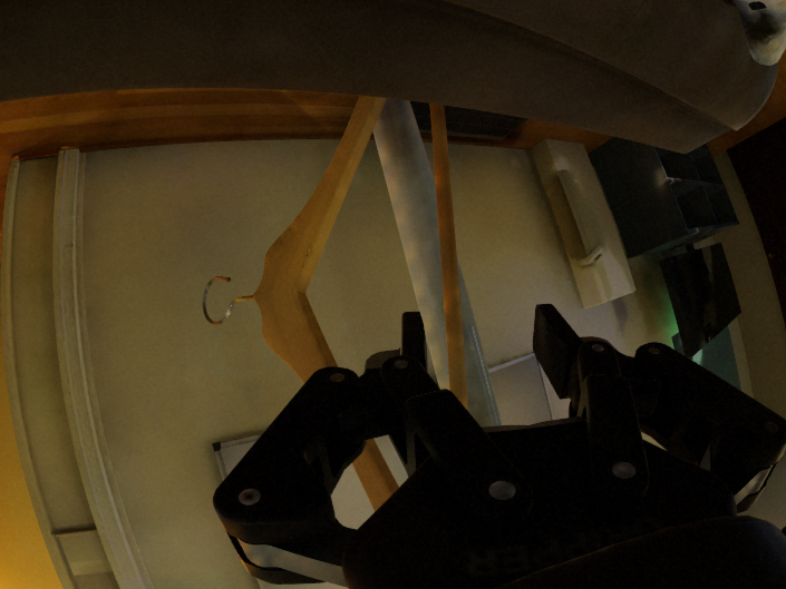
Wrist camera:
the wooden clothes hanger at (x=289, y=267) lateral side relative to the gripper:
Left.
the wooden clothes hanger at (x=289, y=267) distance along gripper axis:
0.113 metres.
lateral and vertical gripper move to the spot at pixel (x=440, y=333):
0.003 metres to the left, 0.056 metres down.
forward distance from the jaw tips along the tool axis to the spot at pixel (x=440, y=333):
0.107 metres.
